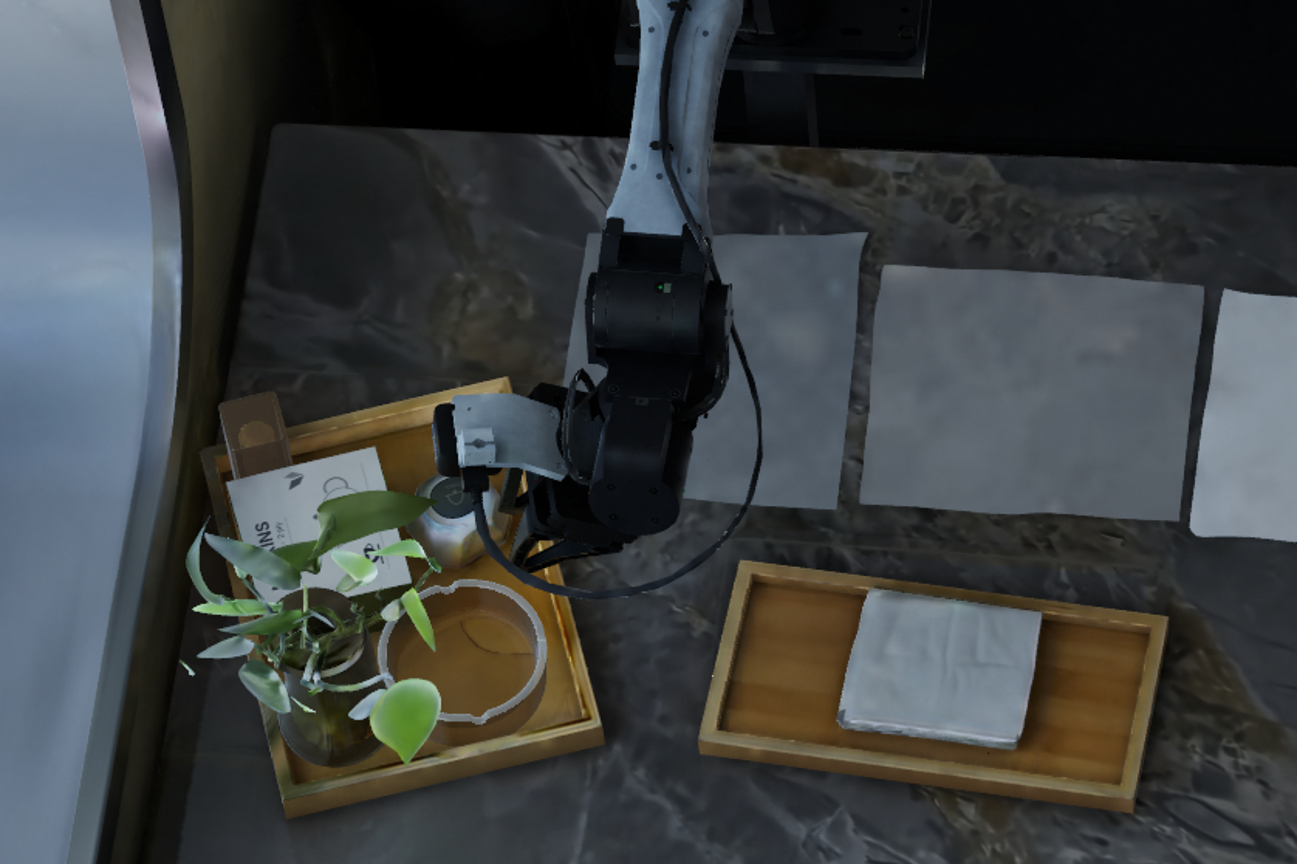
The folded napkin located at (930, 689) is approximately 0.12 meters in width.
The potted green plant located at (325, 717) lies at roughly 4.50 meters from the camera.
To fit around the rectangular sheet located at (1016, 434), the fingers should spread 0.21 meters.
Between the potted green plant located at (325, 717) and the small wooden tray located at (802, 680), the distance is 0.31 meters.
